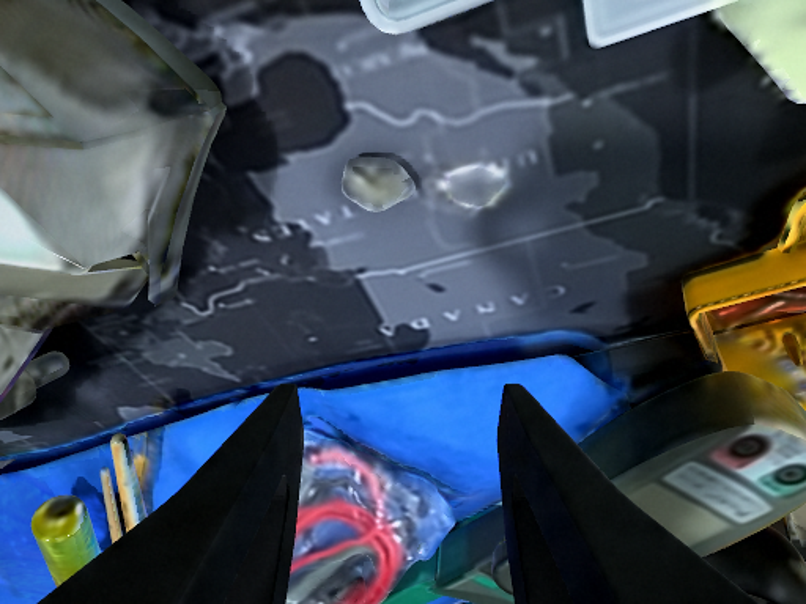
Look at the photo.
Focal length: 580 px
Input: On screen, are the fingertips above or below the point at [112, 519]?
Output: Above
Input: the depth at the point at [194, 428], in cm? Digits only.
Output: 21.4
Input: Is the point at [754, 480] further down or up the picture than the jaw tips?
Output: Down
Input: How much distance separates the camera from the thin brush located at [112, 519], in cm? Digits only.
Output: 23.2
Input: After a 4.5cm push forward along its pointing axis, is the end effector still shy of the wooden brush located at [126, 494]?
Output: Yes
